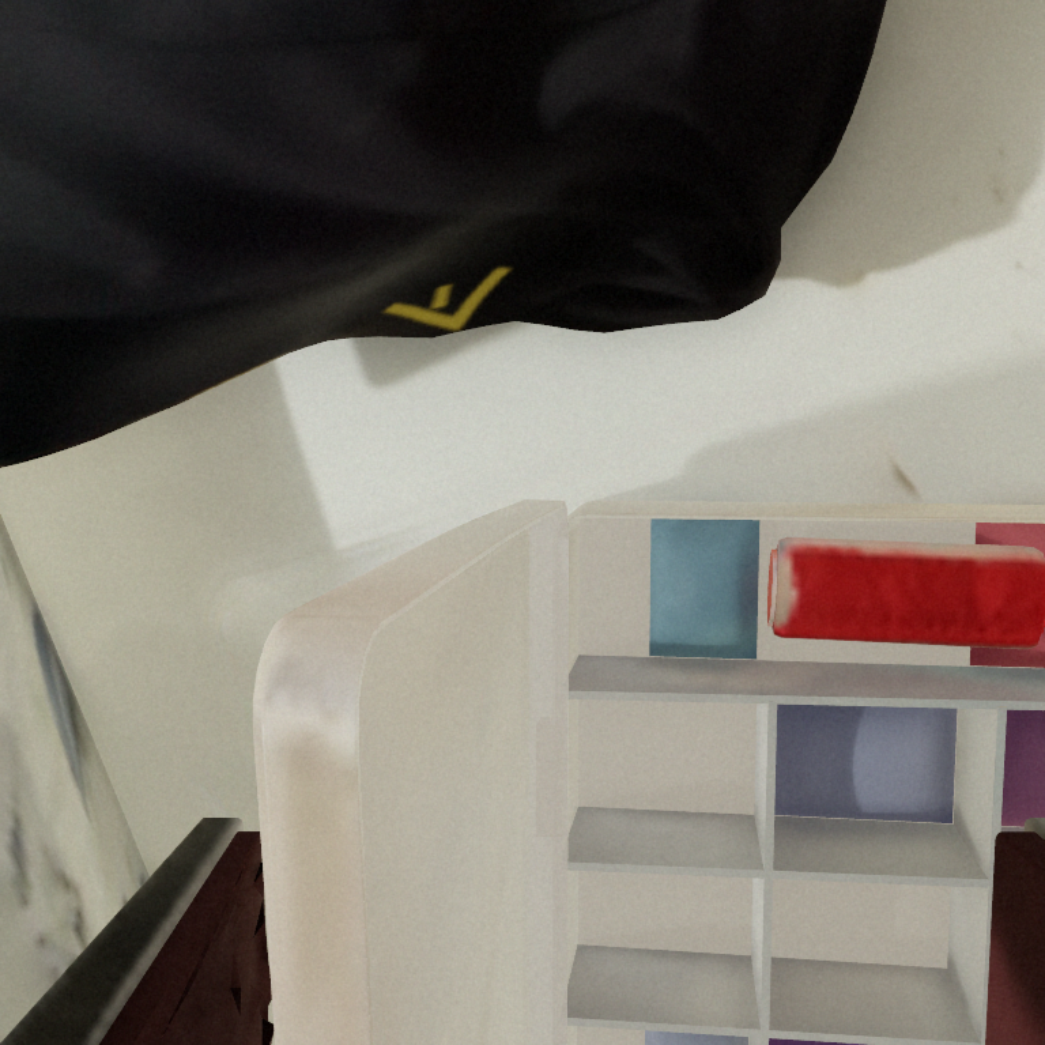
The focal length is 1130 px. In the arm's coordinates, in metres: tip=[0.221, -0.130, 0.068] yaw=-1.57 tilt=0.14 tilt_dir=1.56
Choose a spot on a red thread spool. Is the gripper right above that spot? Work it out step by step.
Red thread spool: pixel (872, 580)
Going straight down, the gripper lands at: (661, 628)
Offset right in the picture ≈ 0.040 m
Offset up in the picture ≈ 0.012 m
Picture right, in the arm's axes = (cos(yaw), sin(yaw)) = (cos(-1.57), sin(-1.57)) = (0.001, -1.000)
Picture up, in the arm's axes = (-sin(yaw), cos(yaw)) = (1.000, 0.001)
Move = offset right * picture right + offset up * picture up = 0.040 * (0.001, -1.000) + 0.012 * (1.000, 0.001) = (0.012, -0.040) m
Target = tip + move = (0.221, -0.130) + (0.012, -0.040) = (0.233, -0.170) m
Length of the move = sqrt(0.012^2 + (-0.040)^2) = 0.042 m
Lined up (within 0.02 m)? 0.042 >= 0.02, so no
